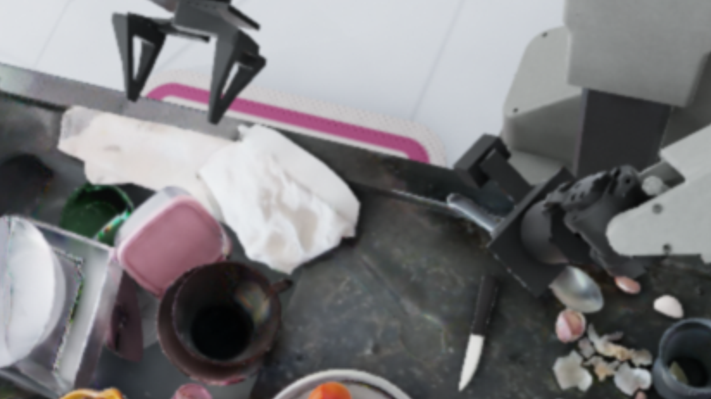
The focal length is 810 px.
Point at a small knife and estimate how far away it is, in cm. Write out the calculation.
Position in the image: (485, 310)
Endpoints: (463, 388), (491, 274)
Apparent size = √((491 − 463)² + (388 − 274)²) = 117 px
Real size ≈ 13.9 cm
Depth = focal length × real size ÷ apparent size = 810 × 13.9 ÷ 117 = 96.2 cm
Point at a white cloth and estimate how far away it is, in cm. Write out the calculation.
Position in the image: (249, 183)
Endpoints: (228, 222), (324, 164)
Apparent size = √((324 − 228)² + (222 − 164)²) = 112 px
Real size ≈ 14.6 cm
Depth = focal length × real size ÷ apparent size = 810 × 14.6 ÷ 112 = 105.6 cm
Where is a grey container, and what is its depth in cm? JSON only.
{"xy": [704, 358], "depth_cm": 84.2}
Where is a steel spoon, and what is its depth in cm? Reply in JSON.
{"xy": [584, 289], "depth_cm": 78.7}
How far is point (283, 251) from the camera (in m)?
1.019
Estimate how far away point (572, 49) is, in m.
1.049
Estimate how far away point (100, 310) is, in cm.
108.5
